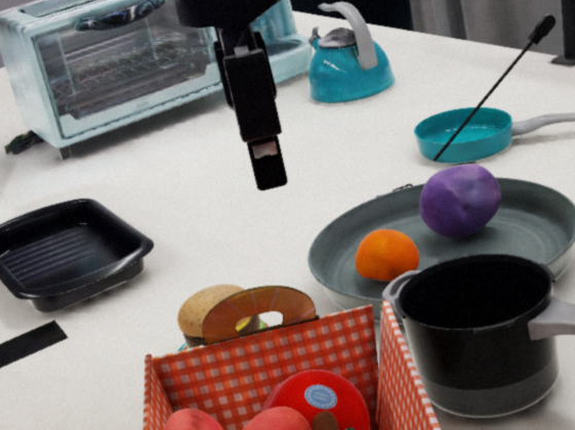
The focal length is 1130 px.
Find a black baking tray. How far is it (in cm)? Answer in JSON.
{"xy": [83, 235], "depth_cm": 130.6}
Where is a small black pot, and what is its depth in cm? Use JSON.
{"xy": [510, 348], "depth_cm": 78.5}
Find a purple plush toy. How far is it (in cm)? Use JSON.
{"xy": [465, 199], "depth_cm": 103.8}
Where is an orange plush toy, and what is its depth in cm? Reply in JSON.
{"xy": [394, 259], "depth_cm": 99.6}
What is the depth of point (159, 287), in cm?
113.9
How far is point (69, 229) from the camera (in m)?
1.334
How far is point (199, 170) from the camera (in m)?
1.438
